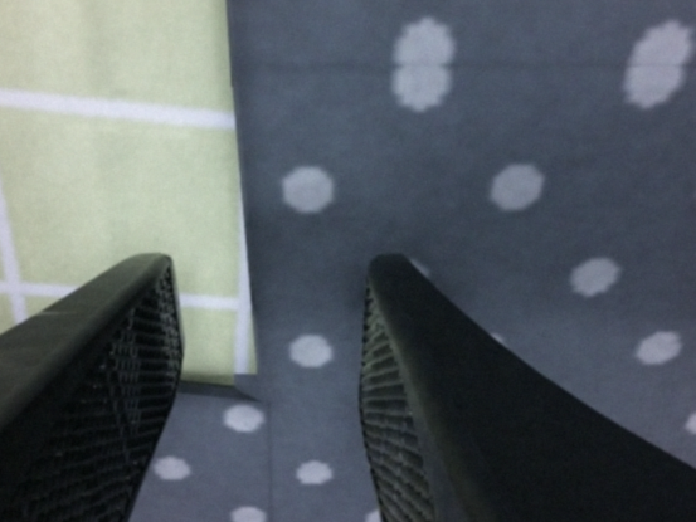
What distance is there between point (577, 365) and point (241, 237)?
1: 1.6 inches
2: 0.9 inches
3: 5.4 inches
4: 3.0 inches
4: 3.0 inches
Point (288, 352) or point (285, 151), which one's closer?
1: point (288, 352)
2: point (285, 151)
2: point (285, 151)
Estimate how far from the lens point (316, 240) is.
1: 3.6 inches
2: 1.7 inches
1: 3.6 inches
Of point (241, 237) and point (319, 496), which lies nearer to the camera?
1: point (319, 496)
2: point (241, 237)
2: point (241, 237)
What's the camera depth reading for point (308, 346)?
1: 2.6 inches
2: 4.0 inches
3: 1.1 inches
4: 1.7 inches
2: 4.0 inches
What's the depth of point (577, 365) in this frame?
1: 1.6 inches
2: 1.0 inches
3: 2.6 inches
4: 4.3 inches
4: 4.3 inches
